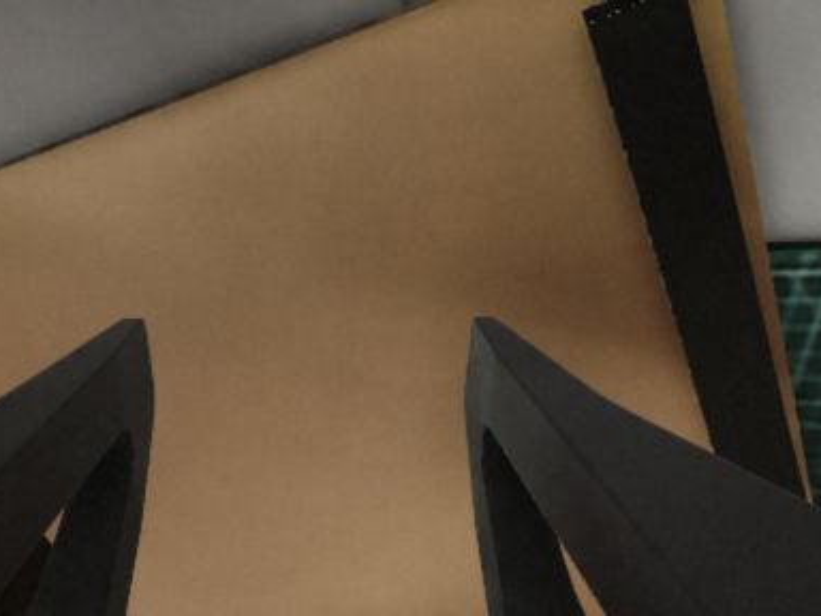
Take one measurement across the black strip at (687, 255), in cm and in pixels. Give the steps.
True span ≈ 2.4 cm
Opposite edges: (656, 264), (743, 239)
Span in the image = √((743 − 656)² + (264 − 239)²) = 91 px
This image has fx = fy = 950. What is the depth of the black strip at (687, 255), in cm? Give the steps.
Distance = focal length × true span ÷ span in the image = 950 × 2.4 ÷ 91 = 25.1 cm
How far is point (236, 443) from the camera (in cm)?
31.5
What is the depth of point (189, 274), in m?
0.28
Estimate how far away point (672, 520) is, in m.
0.06
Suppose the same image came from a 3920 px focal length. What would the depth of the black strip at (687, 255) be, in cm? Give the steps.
Distance = focal length × true span ÷ span in the image = 3920 × 2.4 ÷ 91 = 103.4 cm
